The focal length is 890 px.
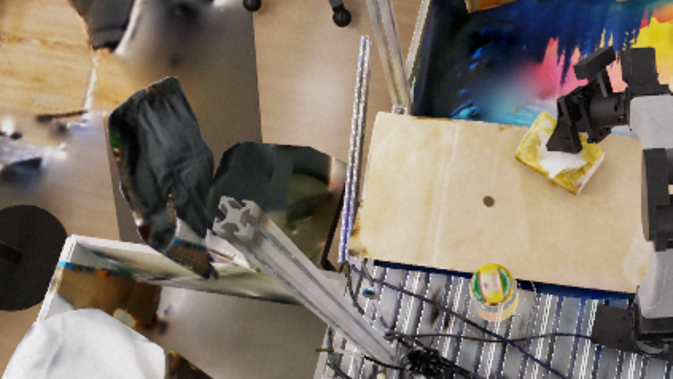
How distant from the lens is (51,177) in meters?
2.664

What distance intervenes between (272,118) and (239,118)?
0.319 feet

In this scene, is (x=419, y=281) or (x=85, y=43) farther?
(x=85, y=43)

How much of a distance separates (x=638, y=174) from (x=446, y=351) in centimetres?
46.9

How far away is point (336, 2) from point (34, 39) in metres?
0.965

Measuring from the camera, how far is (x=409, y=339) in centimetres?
152.8

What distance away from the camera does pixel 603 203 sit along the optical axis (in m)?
1.550

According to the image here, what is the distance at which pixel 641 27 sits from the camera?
1.653 m

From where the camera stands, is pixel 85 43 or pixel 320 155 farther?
pixel 85 43

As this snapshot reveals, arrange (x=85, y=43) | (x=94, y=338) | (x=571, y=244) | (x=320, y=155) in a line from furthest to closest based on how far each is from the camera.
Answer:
(x=85, y=43), (x=94, y=338), (x=320, y=155), (x=571, y=244)

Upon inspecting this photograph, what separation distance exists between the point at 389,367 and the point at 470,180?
37.3 cm

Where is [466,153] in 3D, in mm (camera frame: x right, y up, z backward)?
(241, 66, -1626)

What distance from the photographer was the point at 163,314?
2.232 m

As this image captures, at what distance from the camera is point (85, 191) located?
2.627m

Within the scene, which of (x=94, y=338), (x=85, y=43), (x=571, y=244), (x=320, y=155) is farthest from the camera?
(x=85, y=43)

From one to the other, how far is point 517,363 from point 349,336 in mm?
391

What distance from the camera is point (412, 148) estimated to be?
164.6cm

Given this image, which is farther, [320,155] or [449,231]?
[320,155]

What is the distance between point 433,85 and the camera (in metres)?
1.697

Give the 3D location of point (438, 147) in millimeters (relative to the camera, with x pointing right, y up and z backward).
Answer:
(190, 78, -1639)

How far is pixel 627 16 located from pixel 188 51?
4.723ft

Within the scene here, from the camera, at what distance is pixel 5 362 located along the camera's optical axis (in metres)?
2.508

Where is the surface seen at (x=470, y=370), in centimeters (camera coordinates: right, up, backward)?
(23.1, -31.3, -151.8)
